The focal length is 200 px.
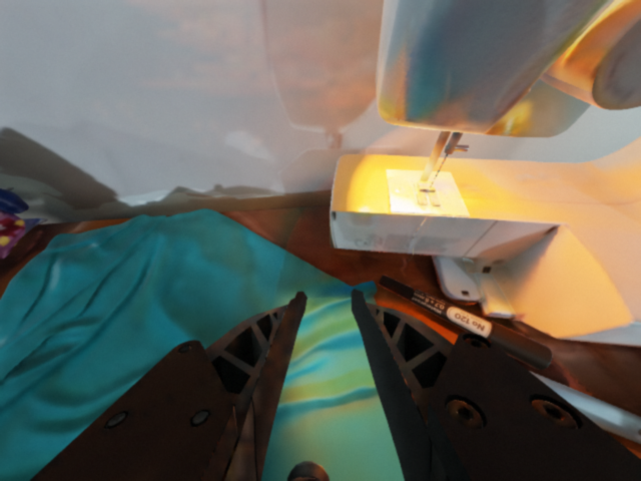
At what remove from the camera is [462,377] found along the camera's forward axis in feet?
0.137

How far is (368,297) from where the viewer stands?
0.206 metres

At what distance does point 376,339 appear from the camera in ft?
0.250

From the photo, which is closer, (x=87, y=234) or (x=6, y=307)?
(x=6, y=307)

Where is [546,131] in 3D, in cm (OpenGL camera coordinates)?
(11.1, 5.3, -9.7)

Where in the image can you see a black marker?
[524, 350]

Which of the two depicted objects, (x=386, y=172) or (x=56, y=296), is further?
(x=56, y=296)

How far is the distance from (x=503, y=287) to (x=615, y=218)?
8.7cm

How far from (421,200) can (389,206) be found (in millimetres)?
26

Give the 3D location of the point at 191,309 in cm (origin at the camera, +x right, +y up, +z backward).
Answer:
(-13.3, -7.1, -20.4)

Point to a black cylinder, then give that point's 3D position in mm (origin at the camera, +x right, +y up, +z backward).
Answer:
(405,292), at (86, -52, -200)

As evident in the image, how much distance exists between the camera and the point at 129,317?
0.201m

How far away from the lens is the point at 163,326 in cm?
19.5

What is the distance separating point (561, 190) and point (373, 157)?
158 millimetres

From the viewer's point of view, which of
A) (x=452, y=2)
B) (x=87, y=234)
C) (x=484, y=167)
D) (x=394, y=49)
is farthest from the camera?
(x=87, y=234)

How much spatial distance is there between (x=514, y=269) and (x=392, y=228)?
4.81 inches

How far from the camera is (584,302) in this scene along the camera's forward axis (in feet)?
0.438

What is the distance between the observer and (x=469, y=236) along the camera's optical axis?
0.548 ft

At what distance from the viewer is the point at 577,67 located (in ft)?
0.207
